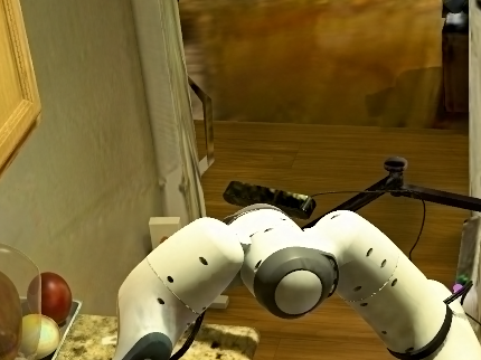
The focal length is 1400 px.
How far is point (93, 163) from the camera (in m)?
3.627
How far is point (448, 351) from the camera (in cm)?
204.8
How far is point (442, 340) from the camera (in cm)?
204.6
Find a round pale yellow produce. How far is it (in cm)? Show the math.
Location: (47, 332)
Endpoints: (46, 356), (52, 319)
Size in pixels = √((52 - 46)² + (356 - 319)²) = 37 px
Physical size ≈ 7.1 cm
Distance = focal length · physical size / size in pixels = 1400 · 7.1 / 37 = 268.6 cm
